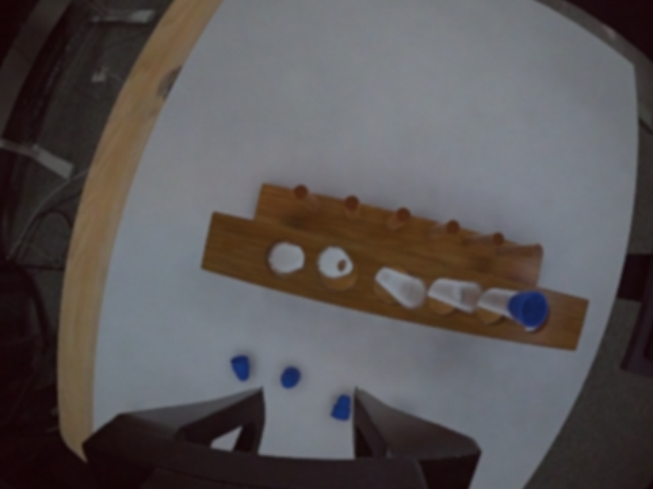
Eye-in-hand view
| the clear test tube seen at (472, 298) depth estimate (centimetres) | 14 |
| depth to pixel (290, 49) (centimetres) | 25 |
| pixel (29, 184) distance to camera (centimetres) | 99 |
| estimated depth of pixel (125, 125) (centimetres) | 29 |
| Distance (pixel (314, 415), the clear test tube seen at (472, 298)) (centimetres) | 18 |
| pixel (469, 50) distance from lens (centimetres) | 24 |
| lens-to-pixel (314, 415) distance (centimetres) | 24 |
